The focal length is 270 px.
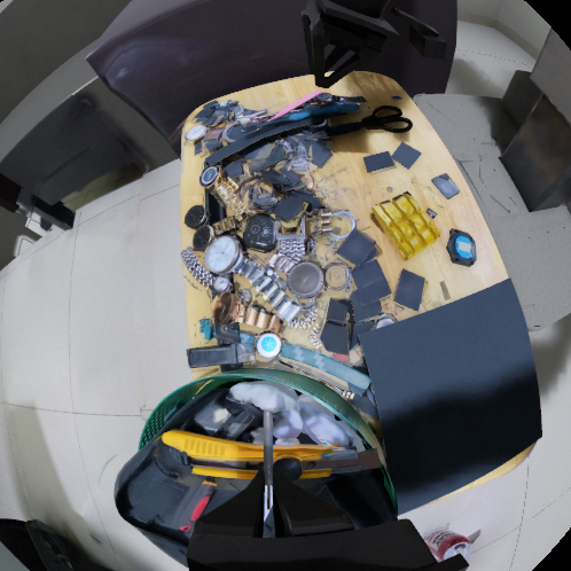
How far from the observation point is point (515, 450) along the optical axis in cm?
21.0

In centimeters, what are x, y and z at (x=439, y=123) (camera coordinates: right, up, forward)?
(30.2, 30.8, 39.1)

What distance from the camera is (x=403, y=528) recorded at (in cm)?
5.3

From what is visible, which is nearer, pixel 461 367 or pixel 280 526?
pixel 280 526

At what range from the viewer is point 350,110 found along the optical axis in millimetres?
357

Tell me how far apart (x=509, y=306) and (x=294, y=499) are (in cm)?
34.2

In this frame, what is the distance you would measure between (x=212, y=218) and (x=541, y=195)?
0.53 metres

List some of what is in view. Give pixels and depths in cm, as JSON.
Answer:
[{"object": "yellow utility knife", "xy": [247, 459], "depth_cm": 19.2}, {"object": "grey-faced metal watch", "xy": [307, 274], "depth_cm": 29.6}, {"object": "large black sheet", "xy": [440, 411], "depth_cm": 23.9}, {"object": "dark square sheet", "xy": [359, 240], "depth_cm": 30.5}, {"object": "red grey screwdriver", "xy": [205, 486], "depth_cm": 19.8}, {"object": "large white-faced watch", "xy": [219, 263], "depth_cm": 30.2}]

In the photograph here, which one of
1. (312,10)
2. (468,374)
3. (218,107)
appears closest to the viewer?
(312,10)

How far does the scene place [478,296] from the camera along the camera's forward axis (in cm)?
27.1

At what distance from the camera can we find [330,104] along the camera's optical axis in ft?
1.19

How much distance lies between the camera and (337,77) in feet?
0.70

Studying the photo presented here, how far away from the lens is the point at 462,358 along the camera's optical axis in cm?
25.0

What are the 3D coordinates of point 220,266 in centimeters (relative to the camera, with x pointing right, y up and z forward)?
(-7.4, 2.2, 30.1)

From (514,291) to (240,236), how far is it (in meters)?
0.37

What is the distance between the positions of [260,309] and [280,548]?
0.25 meters

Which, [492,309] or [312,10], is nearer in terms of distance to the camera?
[312,10]

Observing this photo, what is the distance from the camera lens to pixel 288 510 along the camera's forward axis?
0.07 m
